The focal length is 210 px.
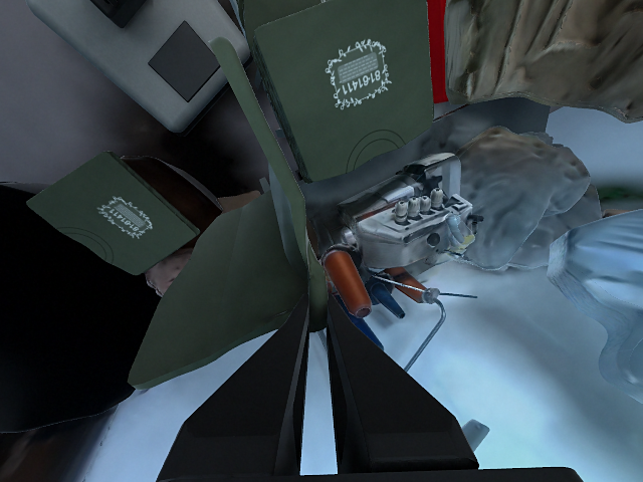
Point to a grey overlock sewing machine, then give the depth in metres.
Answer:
(393,233), 0.444 metres

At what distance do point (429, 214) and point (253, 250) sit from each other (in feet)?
1.31

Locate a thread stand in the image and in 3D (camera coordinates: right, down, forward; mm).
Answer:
(428, 293), at (231, 114, 447)

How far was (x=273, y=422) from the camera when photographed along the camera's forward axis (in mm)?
39

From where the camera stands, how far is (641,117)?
31.9cm

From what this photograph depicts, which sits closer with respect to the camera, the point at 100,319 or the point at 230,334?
the point at 230,334

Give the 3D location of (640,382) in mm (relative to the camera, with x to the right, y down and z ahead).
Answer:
(480, 213, 312)

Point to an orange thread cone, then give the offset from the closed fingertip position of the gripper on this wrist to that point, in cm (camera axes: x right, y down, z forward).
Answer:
[338, 260], offset (4.3, 1.5, 39.8)

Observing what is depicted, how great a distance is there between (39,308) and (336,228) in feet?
2.61

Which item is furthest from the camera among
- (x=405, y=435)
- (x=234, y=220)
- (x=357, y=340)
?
(x=234, y=220)

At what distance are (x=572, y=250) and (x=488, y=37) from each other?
1.331ft

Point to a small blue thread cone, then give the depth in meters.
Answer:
(391, 303), 0.606 meters

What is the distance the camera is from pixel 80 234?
56.2 centimetres

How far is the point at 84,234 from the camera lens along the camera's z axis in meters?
0.56

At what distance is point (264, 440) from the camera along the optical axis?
3.6 cm

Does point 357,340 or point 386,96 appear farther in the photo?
point 386,96

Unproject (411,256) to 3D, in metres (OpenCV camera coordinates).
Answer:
(0.204, 0.035, 0.471)

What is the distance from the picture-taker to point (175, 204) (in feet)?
2.04

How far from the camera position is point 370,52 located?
13.53 inches

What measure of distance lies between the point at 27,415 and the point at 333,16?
1.23 meters

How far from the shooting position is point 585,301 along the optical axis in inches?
12.93
